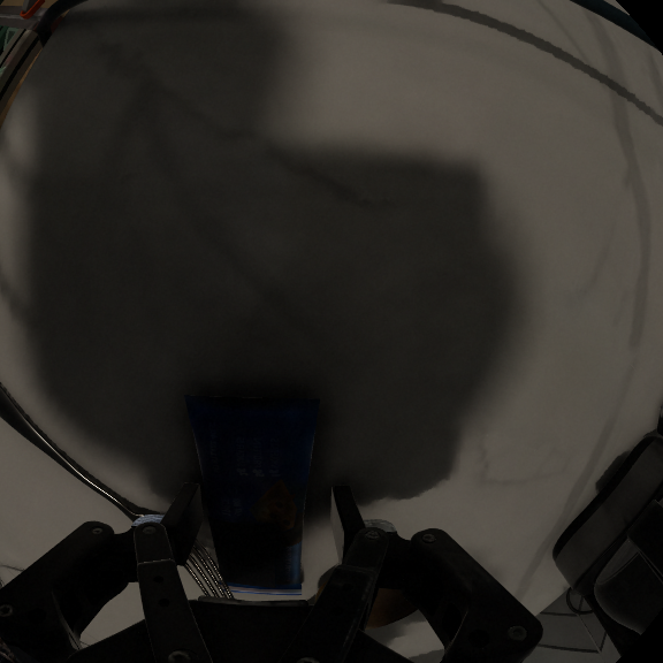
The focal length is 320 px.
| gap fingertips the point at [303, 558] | 5 centimeters |
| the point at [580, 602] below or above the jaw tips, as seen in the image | below |
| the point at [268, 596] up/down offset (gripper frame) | 10 centimeters down |
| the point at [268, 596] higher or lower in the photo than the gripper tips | lower |
